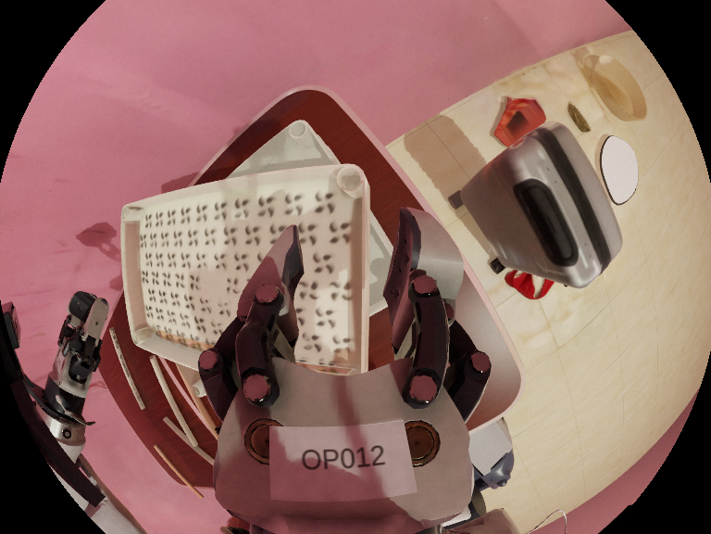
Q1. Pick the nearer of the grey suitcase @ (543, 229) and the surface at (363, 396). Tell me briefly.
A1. The surface at (363, 396), I think.

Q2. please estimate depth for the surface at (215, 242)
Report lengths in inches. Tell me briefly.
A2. Estimated at 8.6 in.

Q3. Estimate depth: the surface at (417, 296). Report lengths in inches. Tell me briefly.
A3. It's 3.0 in away.

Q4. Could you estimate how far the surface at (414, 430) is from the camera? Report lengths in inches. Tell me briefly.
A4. About 2.2 in.

